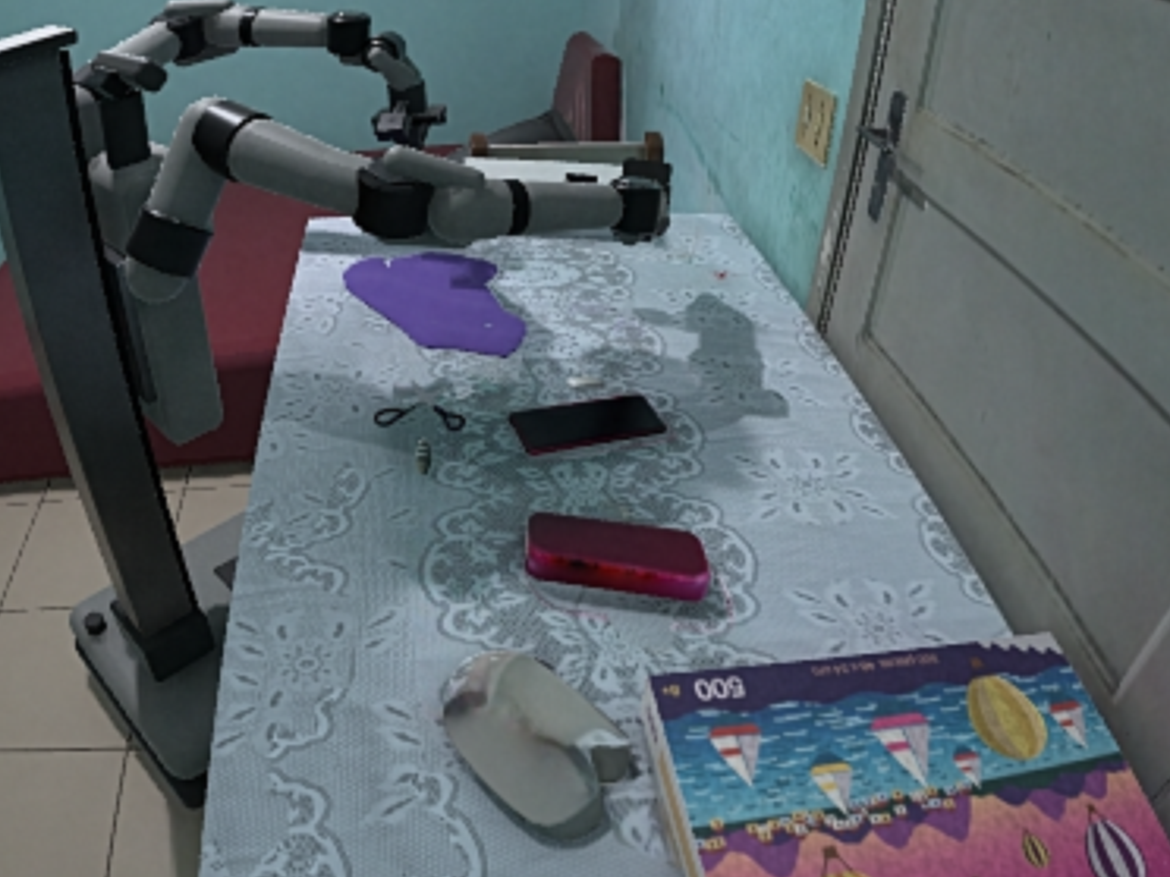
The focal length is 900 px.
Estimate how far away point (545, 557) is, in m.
0.814
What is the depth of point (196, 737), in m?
1.361
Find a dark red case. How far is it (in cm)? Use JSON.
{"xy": [599, 551], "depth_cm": 81.8}
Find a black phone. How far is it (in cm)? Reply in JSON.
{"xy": [545, 432], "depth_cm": 99.6}
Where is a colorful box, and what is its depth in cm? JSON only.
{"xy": [897, 856], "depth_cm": 58.8}
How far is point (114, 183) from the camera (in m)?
0.961
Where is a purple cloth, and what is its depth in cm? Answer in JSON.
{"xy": [470, 315], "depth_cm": 118.9}
